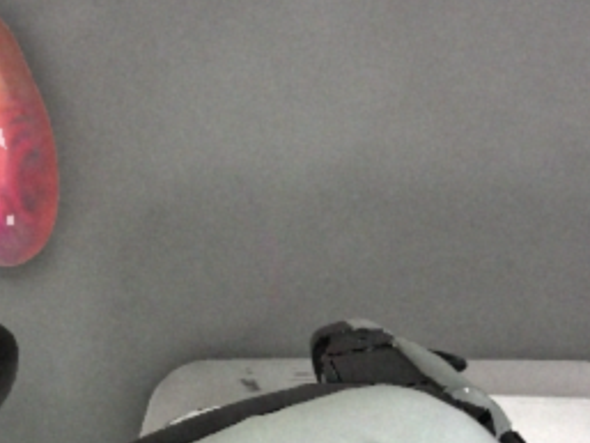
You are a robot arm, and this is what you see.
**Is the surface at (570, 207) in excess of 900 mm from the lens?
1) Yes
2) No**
2) No

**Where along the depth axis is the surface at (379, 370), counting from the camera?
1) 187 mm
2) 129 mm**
2) 129 mm

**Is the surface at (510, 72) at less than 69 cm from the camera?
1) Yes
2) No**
1) Yes

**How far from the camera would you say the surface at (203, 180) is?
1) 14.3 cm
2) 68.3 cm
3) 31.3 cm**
3) 31.3 cm

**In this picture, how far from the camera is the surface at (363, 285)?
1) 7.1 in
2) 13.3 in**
2) 13.3 in

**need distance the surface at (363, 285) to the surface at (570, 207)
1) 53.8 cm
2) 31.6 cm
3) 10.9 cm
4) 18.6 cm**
3) 10.9 cm

